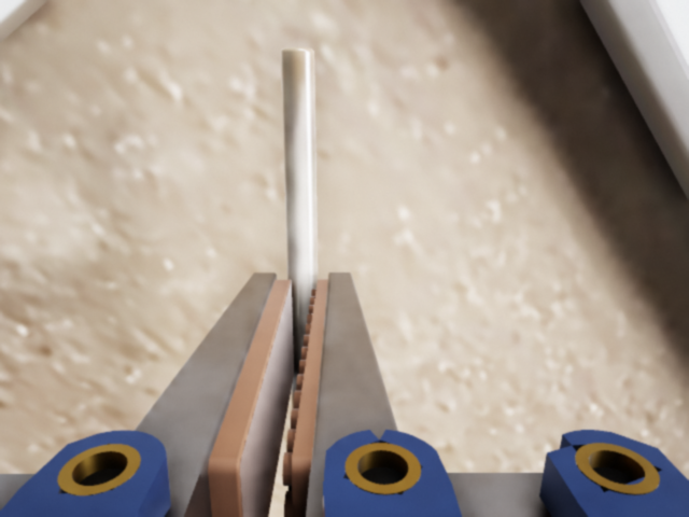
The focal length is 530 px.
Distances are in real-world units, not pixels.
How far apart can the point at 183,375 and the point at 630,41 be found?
112 millimetres

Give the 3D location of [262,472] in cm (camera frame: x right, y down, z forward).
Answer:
(-1.0, 2.6, 6.5)

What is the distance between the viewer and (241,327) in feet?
0.255

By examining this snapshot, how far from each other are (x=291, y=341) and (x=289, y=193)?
0.028 meters

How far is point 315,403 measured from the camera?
0.060 m

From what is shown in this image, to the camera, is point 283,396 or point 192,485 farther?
point 283,396

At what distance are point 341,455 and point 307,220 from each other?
0.193ft

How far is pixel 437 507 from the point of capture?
3.8 cm

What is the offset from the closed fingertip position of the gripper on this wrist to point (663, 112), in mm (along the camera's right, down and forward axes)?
(81, -47, 18)

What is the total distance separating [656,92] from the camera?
0.118m

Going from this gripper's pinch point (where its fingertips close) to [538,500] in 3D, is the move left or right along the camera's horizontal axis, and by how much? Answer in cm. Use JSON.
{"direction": "right", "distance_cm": 2.4}

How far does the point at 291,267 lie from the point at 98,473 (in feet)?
0.195

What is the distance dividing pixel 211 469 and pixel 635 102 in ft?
0.415

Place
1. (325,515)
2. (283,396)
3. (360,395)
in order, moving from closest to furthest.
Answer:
(325,515), (360,395), (283,396)

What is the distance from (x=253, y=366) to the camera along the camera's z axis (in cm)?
6.8

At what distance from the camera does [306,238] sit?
9.8 cm

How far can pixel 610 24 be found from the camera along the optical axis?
0.116 m

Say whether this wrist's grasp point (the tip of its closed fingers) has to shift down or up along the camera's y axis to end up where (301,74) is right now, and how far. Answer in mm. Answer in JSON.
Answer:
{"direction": "up", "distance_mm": 45}

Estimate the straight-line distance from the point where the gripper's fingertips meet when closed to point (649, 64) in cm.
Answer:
9.3

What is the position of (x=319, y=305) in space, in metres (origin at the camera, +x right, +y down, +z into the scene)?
(-0.004, 0.008, 0.088)

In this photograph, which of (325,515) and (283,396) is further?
(283,396)

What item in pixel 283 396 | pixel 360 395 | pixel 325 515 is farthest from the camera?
pixel 283 396

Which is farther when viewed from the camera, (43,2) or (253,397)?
(43,2)

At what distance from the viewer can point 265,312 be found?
0.280ft

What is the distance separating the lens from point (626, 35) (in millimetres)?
114

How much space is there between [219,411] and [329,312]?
2.9 centimetres

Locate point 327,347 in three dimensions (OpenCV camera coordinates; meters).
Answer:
(-0.002, 0.012, 0.072)
